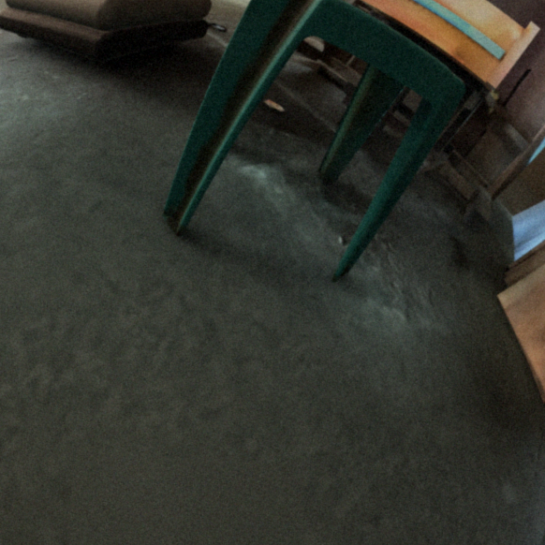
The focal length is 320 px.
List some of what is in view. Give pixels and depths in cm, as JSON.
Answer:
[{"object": "green plastic stool", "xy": [264, 37], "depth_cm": 25.2}]

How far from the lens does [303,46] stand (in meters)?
1.02

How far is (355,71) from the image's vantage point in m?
1.15

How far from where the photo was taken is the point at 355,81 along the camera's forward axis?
3.720ft

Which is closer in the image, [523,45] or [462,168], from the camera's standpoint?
[523,45]

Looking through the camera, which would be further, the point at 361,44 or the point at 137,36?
the point at 137,36

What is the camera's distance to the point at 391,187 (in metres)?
0.33

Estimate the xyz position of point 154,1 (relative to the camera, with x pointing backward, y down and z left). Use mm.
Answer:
(-502, -620, 278)

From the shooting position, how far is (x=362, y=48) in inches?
8.60

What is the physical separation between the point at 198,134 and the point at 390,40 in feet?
0.74

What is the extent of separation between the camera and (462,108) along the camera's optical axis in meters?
0.62

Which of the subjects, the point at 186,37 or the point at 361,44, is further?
the point at 186,37

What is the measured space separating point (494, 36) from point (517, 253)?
2.859 feet

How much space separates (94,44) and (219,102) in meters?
0.46

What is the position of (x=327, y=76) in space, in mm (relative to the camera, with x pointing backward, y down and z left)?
(-1160, -838, -234)

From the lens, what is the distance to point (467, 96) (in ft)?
1.94

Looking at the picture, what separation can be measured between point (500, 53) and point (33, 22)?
39.88 inches

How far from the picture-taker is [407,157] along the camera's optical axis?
0.30 metres
